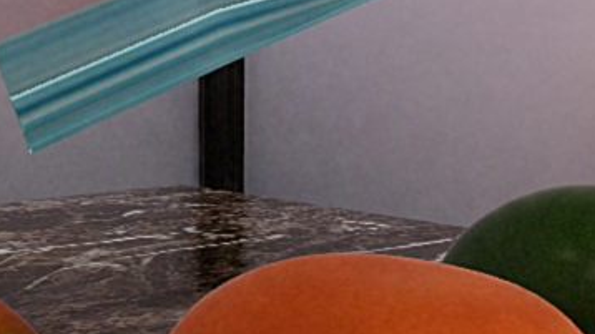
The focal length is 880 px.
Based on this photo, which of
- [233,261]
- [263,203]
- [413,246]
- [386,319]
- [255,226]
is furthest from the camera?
[263,203]

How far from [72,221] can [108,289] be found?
17.6cm

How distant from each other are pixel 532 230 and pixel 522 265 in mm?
10

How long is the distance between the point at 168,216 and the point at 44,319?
0.233 metres

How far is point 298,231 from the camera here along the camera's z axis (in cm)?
52.2

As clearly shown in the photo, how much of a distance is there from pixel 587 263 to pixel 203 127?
0.592 m

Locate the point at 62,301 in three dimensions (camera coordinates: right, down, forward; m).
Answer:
(-0.096, 0.055, 0.366)

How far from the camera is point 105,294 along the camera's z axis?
37.6cm

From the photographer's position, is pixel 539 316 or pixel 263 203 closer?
pixel 539 316

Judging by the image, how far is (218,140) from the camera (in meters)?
0.771

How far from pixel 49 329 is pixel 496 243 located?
0.577 ft

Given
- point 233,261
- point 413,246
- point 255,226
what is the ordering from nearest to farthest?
point 233,261, point 413,246, point 255,226

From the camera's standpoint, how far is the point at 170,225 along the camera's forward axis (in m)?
0.541

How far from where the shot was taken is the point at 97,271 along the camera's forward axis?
1.373 ft

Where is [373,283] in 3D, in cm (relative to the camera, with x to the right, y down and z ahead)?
(1.2, 1.9, 14.3)

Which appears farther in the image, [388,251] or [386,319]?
[388,251]

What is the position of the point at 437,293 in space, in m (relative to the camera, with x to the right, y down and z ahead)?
(0.022, 0.020, 0.139)

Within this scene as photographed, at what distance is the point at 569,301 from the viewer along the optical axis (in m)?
0.214

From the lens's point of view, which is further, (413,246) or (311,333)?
(413,246)

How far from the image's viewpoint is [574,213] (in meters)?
0.226

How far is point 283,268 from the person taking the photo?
155 millimetres

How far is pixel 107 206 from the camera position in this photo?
1.994 ft

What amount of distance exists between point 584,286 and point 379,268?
0.272 feet
